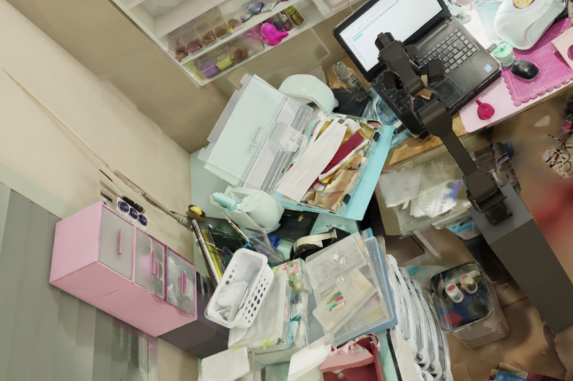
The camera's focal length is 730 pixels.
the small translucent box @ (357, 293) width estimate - 0.08 m
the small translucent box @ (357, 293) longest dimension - 0.18 m
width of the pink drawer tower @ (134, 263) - 0.23 m
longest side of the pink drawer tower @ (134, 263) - 0.44 m
